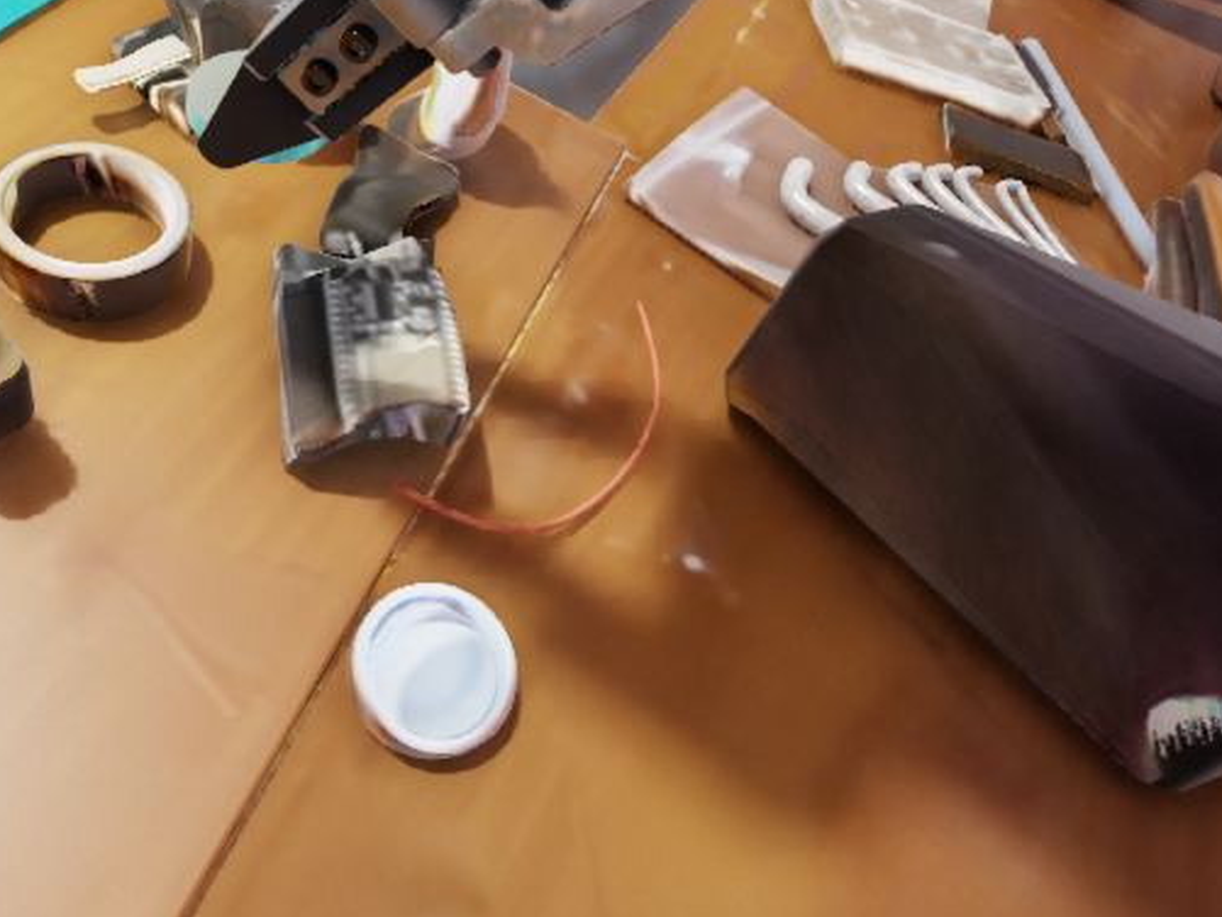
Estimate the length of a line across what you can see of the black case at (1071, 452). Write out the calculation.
Real size: about 9.0 cm
Opposite edges: (941, 594), (1200, 314)
Size in the image = sqrt((1200 - 941)^2 + (594 - 314)^2) = 381 px
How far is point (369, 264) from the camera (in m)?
0.252
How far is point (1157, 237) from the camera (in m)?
0.370
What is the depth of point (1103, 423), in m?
0.219
